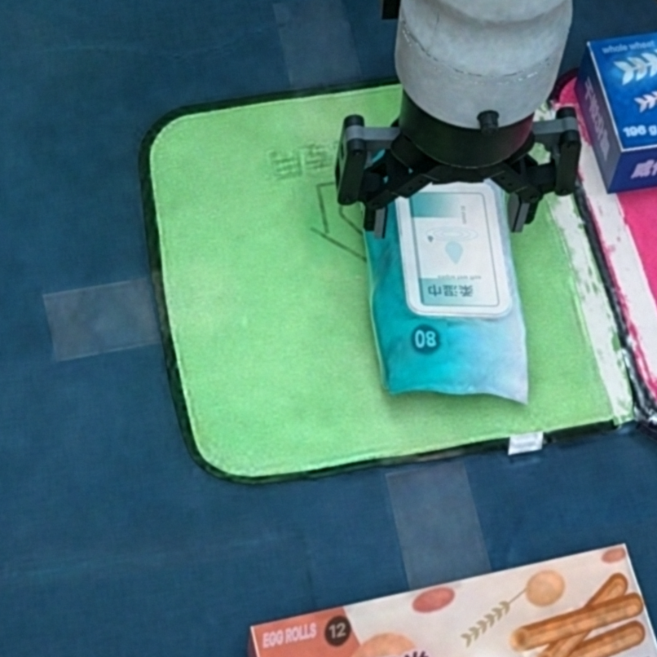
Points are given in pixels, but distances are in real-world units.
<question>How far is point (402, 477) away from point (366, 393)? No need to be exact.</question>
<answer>Approx. 6 cm.</answer>
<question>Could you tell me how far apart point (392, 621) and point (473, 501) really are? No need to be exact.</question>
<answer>Approx. 12 cm.</answer>
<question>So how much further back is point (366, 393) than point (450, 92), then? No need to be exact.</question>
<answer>Approx. 20 cm.</answer>
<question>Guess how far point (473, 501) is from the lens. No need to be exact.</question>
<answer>Approx. 95 cm.</answer>
